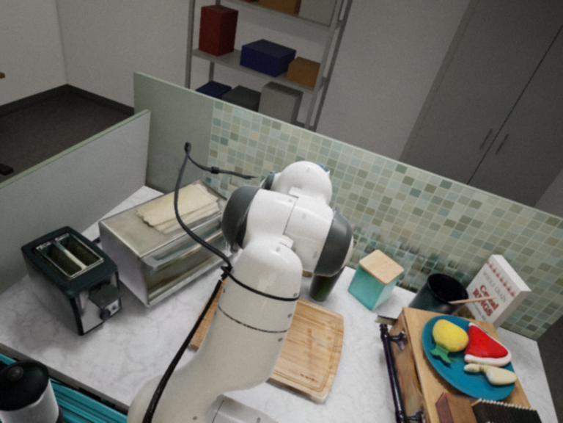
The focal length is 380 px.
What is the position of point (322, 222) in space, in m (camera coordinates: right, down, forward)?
(0.062, 0.017, 0.578)

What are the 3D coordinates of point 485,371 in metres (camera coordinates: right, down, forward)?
(0.541, 0.424, 1.002)

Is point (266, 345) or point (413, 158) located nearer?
point (266, 345)

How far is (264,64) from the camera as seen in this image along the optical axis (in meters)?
2.71

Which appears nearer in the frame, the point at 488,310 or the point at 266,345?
the point at 266,345

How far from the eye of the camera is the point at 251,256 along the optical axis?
1.676 feet

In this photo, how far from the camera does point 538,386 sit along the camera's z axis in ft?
3.89

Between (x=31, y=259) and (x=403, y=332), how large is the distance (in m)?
1.02

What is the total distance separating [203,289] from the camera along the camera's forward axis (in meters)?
1.22

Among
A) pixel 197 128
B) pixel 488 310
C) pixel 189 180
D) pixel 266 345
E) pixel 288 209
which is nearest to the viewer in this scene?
pixel 266 345

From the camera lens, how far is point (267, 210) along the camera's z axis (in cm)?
57.7

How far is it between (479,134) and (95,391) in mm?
2459

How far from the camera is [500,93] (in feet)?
7.41

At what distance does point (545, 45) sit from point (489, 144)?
60.4cm

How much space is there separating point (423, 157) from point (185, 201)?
6.341 feet

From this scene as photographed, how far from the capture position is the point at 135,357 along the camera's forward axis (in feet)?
3.27

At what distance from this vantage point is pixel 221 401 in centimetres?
55.6
